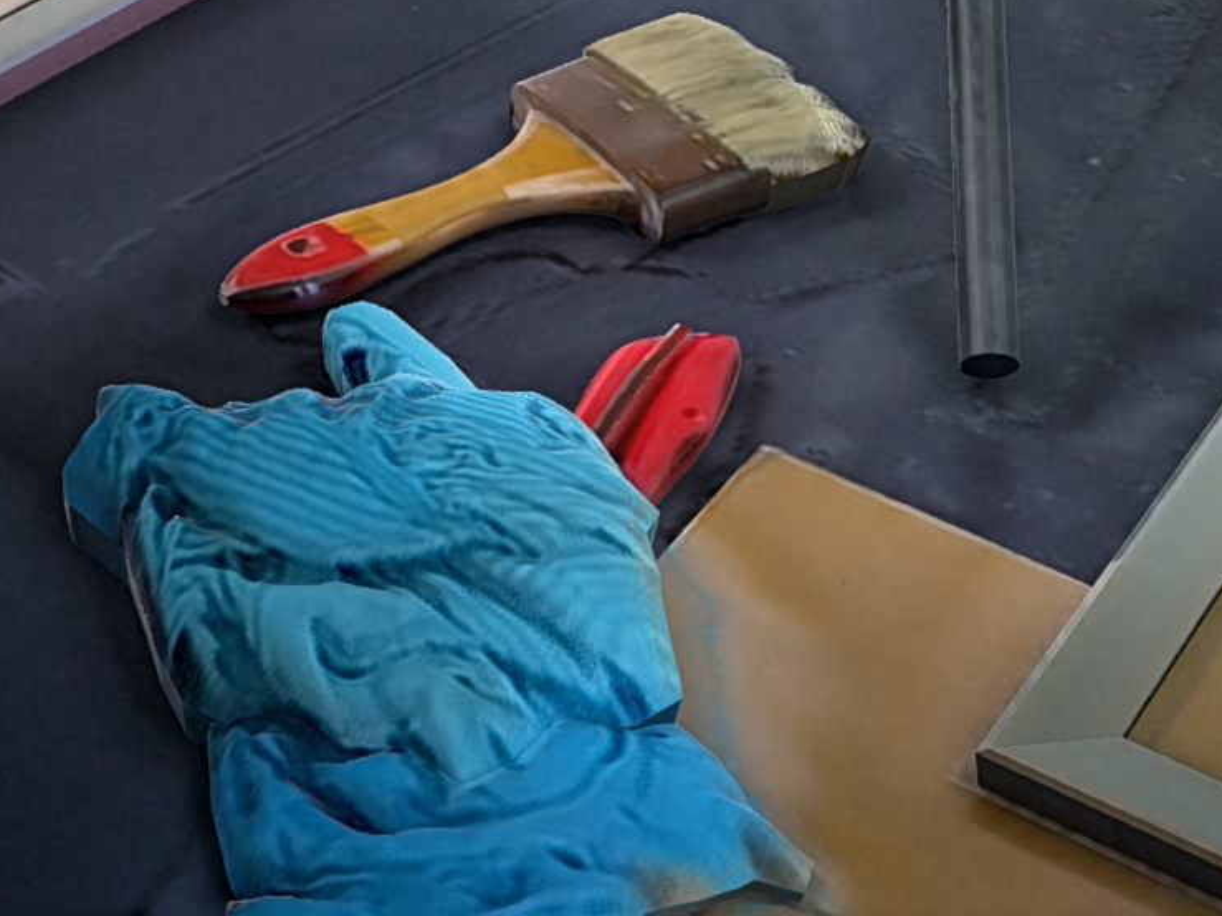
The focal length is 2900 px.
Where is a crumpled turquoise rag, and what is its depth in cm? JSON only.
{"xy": [376, 596], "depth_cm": 64.7}
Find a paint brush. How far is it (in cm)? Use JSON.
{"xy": [645, 138], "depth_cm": 83.1}
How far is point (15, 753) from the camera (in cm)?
64.7
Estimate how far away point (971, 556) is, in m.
0.72
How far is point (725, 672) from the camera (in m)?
0.68
